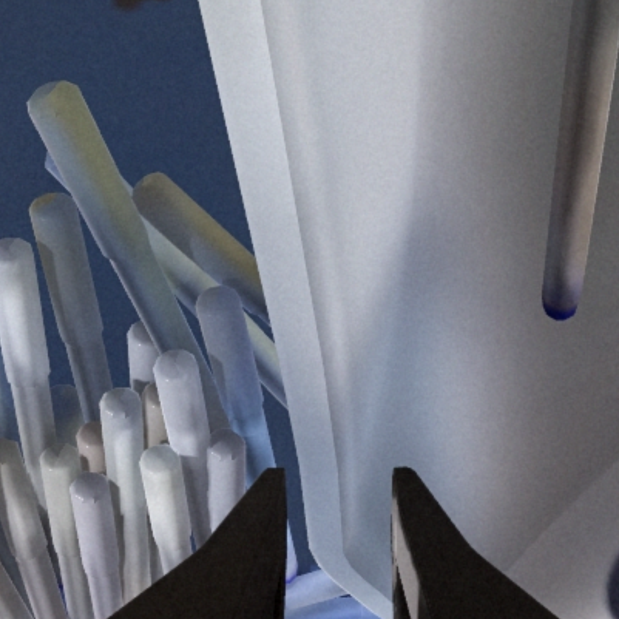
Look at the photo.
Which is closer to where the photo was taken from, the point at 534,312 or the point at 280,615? the point at 280,615
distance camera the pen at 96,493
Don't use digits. two hundred seventy-seven millimetres
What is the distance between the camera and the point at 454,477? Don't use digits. two hundred thirty-three millimetres
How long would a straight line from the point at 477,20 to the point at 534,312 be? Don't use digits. eighty-one millimetres
